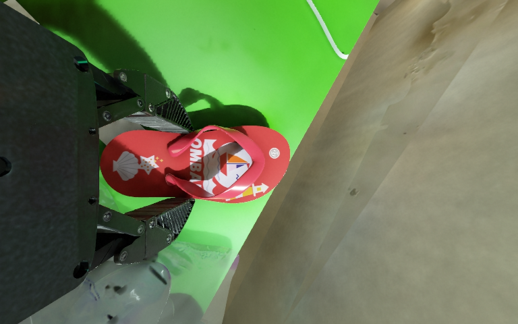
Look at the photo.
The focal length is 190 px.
To be aimed dead at the curved white strip at x=312, y=7, I should move in my camera view up.
Compared with the jaws, the curved white strip at x=312, y=7 is off to the right.
The curved white strip at x=312, y=7 lies ahead of the gripper tips, along the gripper axis, by 2.5 in.
